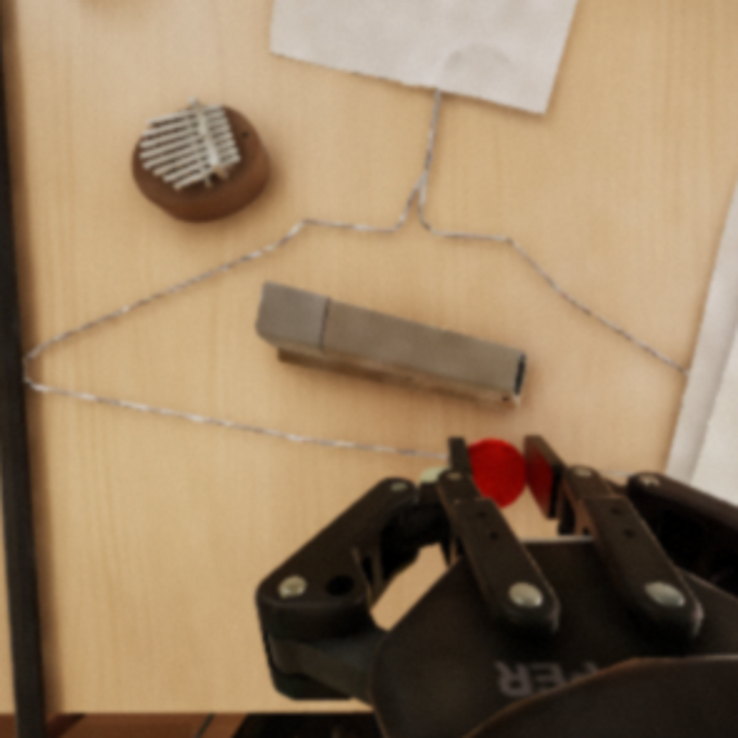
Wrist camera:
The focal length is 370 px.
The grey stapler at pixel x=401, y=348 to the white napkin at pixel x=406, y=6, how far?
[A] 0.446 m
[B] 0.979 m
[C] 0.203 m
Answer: C
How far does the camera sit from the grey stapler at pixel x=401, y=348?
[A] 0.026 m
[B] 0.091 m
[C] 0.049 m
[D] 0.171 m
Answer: D
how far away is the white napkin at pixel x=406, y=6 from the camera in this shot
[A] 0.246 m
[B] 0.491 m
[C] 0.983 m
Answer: A
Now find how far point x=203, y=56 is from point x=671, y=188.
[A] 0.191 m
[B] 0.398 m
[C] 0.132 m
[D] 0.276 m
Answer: D
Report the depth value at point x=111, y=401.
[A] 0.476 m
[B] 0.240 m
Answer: B
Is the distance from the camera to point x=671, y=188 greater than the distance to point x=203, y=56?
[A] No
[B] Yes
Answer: A
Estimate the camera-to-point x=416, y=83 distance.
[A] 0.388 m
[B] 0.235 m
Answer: B
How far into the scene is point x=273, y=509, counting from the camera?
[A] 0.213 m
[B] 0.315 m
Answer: A
